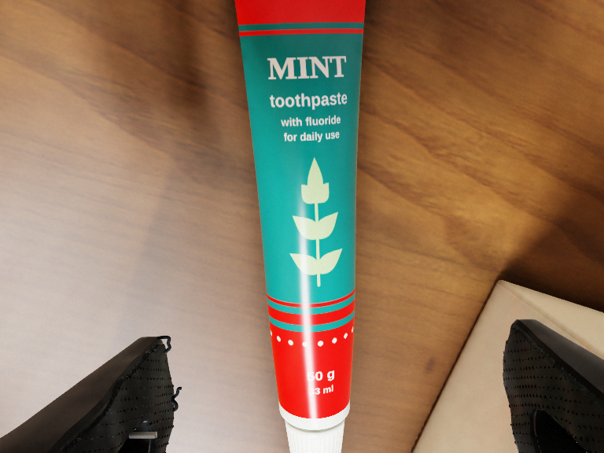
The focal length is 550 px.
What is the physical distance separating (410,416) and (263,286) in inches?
2.82

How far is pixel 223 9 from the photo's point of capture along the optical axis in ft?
0.448

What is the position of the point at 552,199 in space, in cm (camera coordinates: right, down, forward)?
(7.9, -0.9, 17.2)

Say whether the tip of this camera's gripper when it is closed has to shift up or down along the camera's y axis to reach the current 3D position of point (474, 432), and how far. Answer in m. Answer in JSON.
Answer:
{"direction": "down", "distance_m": 0.037}

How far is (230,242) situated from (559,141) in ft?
0.341

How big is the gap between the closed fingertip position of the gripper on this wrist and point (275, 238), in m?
0.049

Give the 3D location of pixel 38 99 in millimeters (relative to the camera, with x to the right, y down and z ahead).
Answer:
(-64, -31, 134)

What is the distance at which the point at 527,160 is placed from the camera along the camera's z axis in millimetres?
166

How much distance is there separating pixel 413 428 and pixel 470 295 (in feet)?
0.166

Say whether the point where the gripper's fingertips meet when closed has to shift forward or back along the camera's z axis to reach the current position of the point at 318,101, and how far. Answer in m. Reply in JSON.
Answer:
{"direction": "forward", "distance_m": 0.032}

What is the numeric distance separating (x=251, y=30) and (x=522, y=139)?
8.8 cm

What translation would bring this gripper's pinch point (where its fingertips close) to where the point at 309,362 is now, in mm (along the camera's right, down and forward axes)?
(-4, 12, 49)

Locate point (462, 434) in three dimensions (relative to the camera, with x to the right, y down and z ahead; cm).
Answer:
(4.9, 6.4, 16.7)

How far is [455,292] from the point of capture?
6.87 inches

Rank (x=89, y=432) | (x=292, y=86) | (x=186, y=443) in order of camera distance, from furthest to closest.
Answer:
1. (x=186, y=443)
2. (x=292, y=86)
3. (x=89, y=432)

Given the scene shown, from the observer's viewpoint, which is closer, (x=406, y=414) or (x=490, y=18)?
(x=490, y=18)

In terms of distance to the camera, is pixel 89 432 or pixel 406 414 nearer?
pixel 89 432

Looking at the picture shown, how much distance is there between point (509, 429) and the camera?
15.1 centimetres

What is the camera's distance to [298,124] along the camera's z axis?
13.0cm

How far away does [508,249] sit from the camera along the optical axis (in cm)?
17.4

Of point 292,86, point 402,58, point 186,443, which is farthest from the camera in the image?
point 186,443

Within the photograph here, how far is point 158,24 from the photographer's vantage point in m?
0.134

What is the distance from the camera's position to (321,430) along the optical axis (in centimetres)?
15.5

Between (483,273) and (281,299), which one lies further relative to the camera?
(483,273)

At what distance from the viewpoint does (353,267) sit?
0.485 feet

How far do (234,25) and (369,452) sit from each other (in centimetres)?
14.2

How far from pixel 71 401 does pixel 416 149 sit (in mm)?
116
